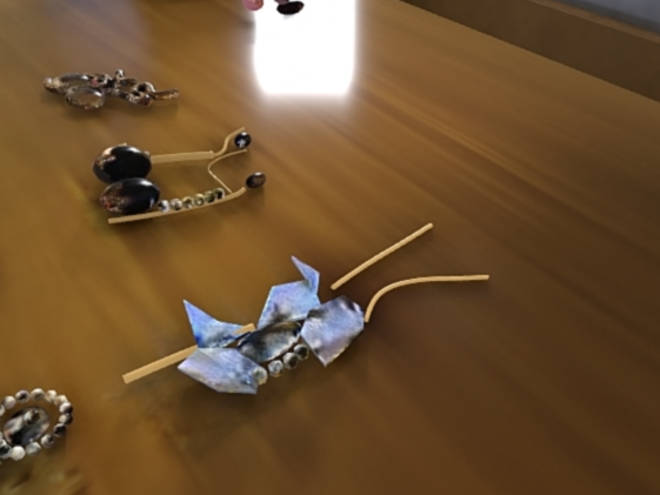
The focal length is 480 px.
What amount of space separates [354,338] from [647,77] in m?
1.780

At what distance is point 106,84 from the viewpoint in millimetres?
176

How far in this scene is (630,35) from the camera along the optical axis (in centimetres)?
147.5

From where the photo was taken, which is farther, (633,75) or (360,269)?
(633,75)

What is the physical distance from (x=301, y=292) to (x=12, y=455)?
0.057m

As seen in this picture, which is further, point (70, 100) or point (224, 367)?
point (70, 100)

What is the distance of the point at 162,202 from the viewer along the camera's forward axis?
4.98 inches

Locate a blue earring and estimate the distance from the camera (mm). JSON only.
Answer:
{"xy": [291, 300], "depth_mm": 102}

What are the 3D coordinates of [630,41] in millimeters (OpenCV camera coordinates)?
(927, -632, 1481)

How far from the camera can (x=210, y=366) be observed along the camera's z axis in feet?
0.287

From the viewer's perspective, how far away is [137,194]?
0.126 meters

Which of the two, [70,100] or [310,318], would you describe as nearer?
[310,318]

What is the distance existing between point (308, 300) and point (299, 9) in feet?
0.607

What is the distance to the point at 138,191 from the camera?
12.6 centimetres

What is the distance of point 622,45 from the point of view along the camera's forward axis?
1.501 meters

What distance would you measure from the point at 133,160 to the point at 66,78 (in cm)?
6.6

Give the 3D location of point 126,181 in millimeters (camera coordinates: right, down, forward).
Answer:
(-52, -16, 129)

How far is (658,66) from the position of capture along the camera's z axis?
144.4cm
